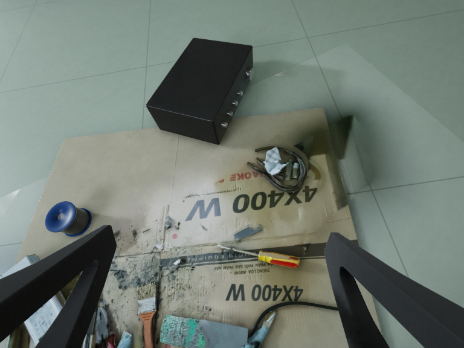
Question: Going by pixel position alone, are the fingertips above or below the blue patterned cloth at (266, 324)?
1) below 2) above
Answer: 2

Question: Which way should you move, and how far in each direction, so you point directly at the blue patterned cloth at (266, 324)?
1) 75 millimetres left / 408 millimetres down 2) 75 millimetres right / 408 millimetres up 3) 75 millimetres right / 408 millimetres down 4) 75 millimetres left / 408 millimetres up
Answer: 3

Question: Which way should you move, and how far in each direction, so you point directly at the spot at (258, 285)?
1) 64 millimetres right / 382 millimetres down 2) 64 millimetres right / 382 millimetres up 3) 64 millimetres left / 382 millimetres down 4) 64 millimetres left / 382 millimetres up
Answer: 1

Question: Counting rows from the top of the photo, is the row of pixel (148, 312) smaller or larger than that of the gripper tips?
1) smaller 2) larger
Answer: 2

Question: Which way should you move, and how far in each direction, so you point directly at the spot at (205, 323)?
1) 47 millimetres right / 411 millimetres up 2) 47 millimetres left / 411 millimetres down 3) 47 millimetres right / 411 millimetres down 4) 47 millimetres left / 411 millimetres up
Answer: 2

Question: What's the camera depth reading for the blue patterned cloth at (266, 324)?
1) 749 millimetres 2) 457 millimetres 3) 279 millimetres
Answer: 2

